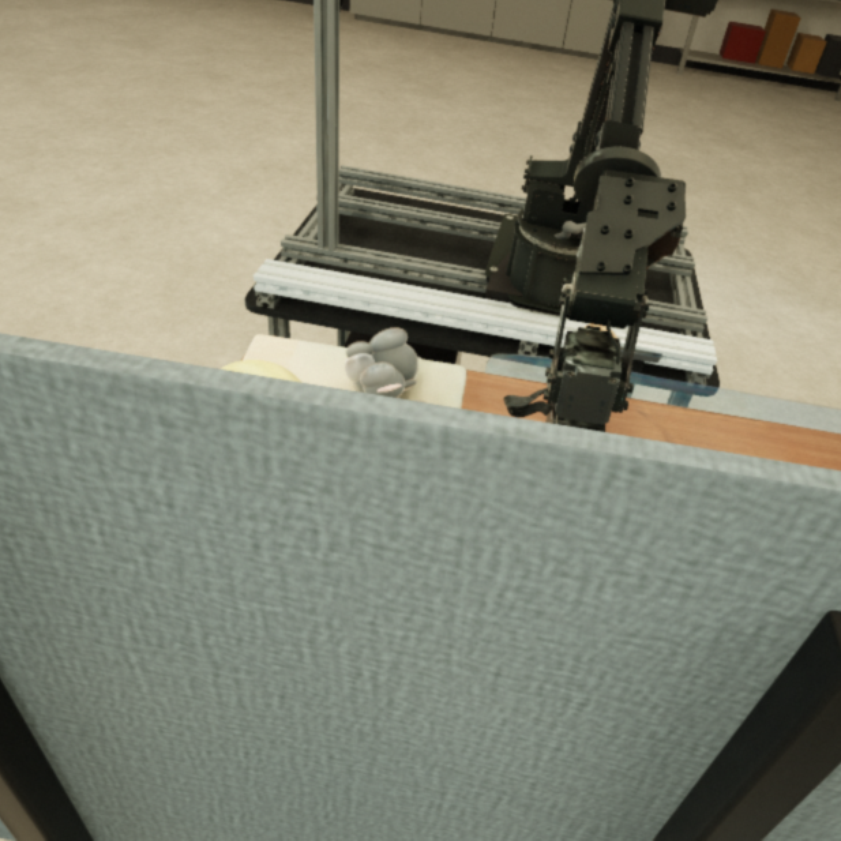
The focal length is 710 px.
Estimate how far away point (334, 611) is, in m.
0.236
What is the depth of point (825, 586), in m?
0.198
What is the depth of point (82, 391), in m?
0.186
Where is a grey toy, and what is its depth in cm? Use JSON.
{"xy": [387, 374], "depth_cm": 42.9}
